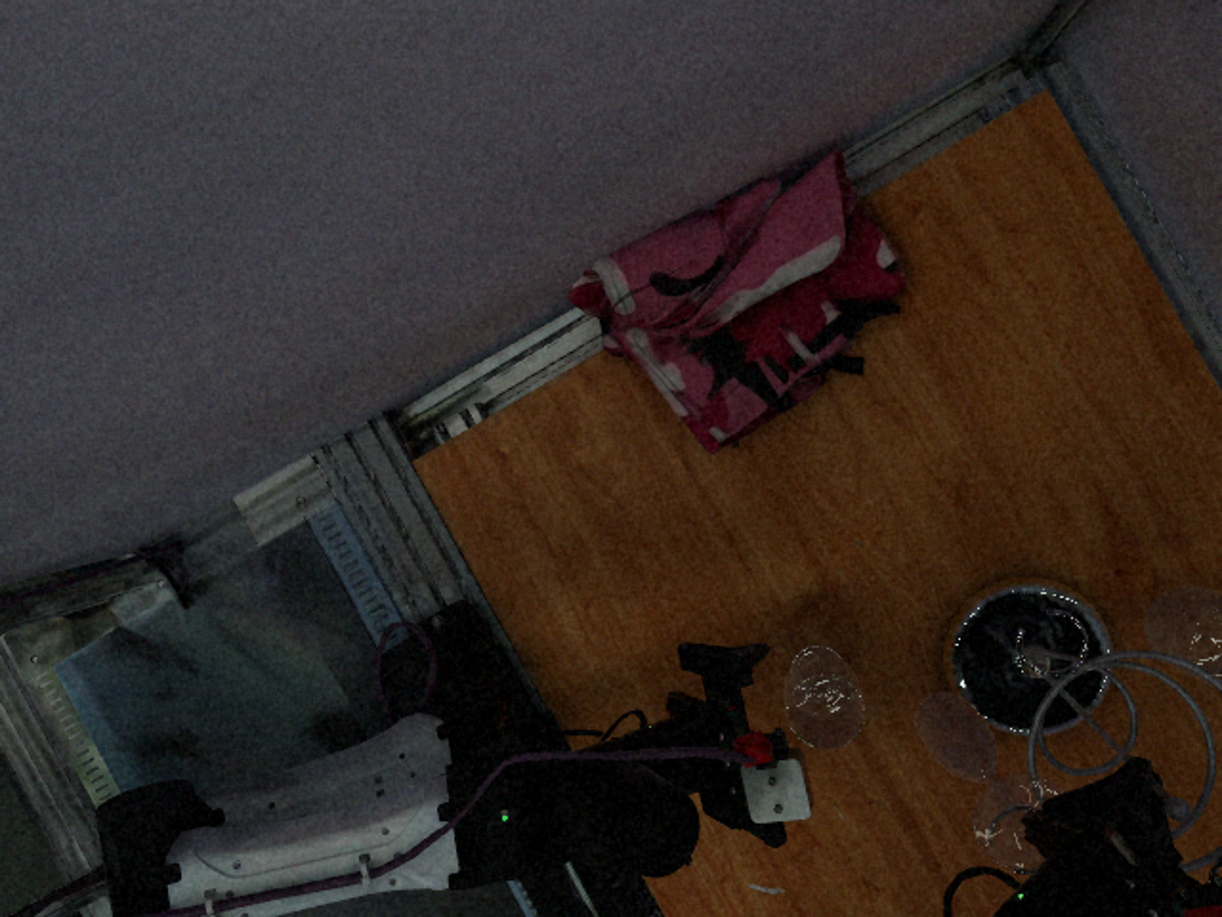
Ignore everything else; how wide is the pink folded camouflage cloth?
about 25.4 cm

